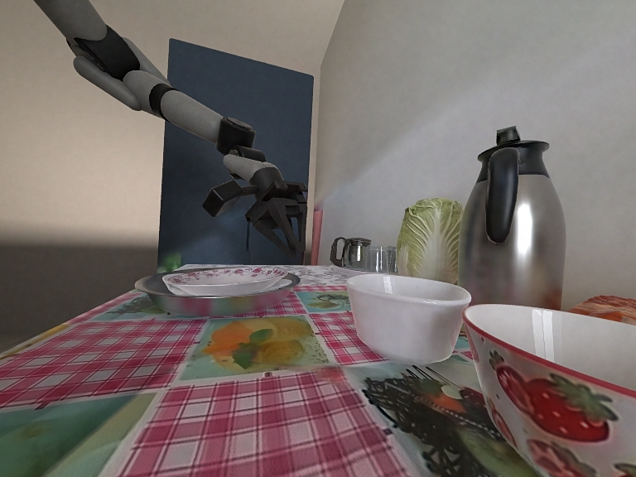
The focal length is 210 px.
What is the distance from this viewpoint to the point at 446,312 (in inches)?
6.29

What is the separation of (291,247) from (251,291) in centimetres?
9.2

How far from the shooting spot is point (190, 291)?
28.3 centimetres

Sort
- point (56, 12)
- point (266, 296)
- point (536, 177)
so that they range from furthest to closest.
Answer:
point (56, 12) > point (536, 177) > point (266, 296)

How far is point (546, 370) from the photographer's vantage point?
81 mm

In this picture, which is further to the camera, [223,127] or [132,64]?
[132,64]

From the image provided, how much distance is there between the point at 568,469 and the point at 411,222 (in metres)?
0.435

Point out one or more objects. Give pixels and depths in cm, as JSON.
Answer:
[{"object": "pink floral round plate", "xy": [264, 280], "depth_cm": 29.3}, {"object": "steel tray", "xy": [162, 298], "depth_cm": 25.0}, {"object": "white square bowl", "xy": [398, 322], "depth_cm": 17.0}]

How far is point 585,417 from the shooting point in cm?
7.5

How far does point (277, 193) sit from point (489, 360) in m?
0.297

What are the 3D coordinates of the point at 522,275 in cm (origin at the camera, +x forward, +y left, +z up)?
(29.2, -28.2, -5.1)

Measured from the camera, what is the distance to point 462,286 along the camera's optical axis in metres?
0.359

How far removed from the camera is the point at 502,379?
99mm

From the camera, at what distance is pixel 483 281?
0.322 meters

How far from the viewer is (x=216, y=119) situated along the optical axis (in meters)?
0.390

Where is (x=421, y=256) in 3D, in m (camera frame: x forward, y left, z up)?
(0.460, -0.225, -0.039)

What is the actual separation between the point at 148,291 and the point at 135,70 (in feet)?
1.444

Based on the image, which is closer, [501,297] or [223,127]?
[501,297]
